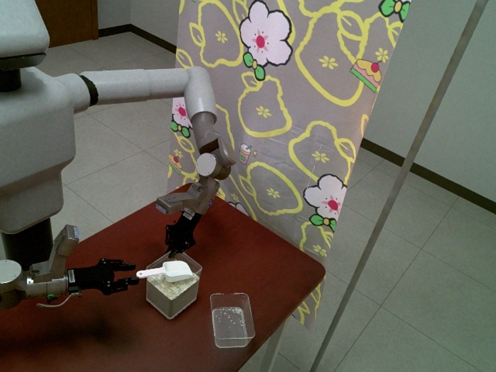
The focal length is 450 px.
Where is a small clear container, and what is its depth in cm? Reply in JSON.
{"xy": [233, 316], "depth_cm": 121.8}
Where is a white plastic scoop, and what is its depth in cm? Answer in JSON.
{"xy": [181, 270], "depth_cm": 118.7}
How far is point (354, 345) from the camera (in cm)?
209.8
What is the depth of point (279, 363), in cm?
196.0
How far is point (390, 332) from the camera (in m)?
2.193
